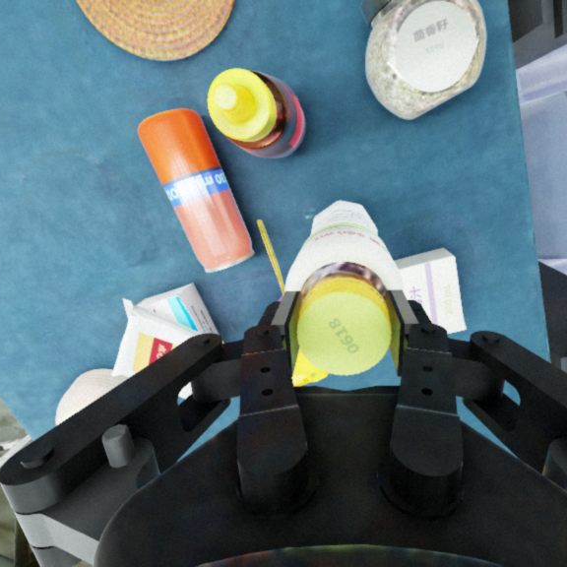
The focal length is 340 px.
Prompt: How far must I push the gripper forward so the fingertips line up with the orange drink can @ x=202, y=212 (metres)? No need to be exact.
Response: 0.17 metres or so.

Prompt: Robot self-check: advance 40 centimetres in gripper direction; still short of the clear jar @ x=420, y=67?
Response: No.

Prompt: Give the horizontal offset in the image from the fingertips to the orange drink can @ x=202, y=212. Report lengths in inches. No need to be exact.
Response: 5 inches left.

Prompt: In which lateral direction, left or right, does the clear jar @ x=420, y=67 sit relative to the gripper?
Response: Right.

